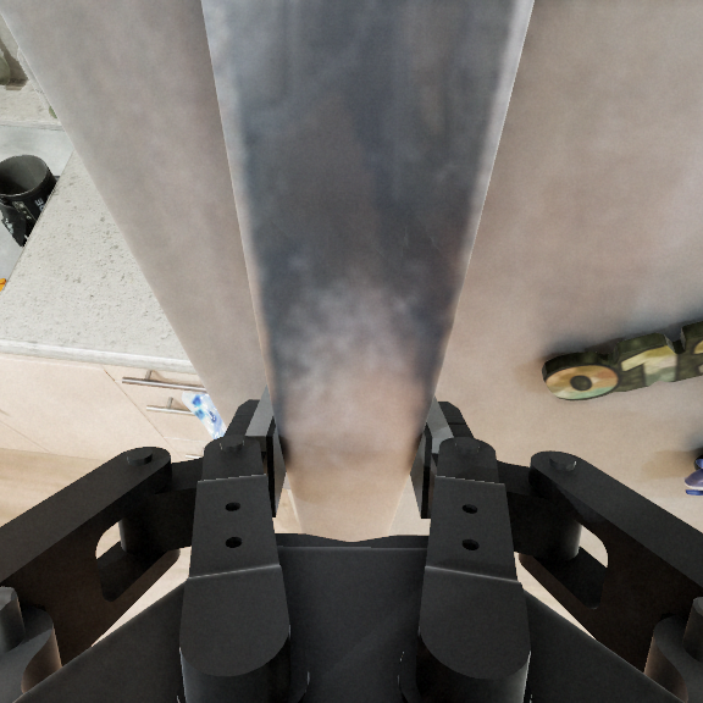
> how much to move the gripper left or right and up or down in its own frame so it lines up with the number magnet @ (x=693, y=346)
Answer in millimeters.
106 to the right, then 20 up
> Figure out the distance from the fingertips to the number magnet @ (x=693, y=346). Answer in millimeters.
109
